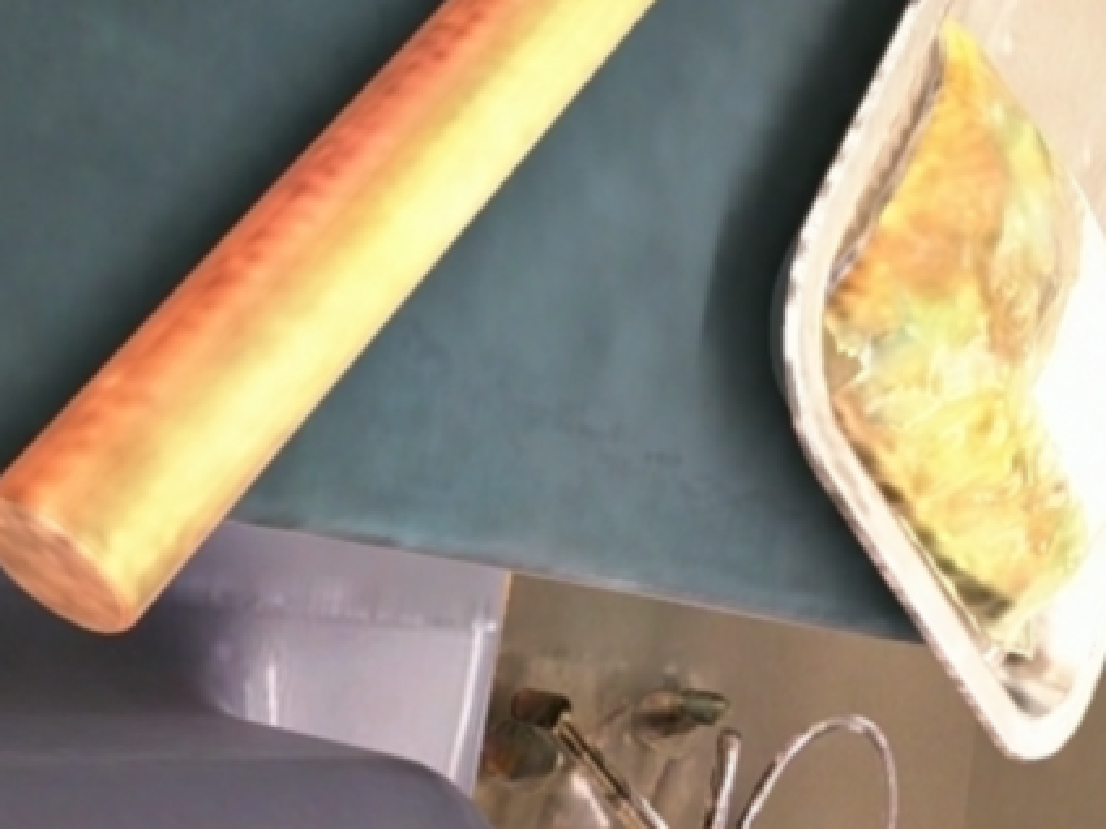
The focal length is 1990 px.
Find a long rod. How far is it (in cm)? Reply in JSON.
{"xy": [447, 97], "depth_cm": 30.5}
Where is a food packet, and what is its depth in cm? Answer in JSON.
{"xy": [945, 368], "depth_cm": 42.9}
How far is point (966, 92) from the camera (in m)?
0.46
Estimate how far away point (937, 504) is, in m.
0.45
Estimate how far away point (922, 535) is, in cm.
46.0
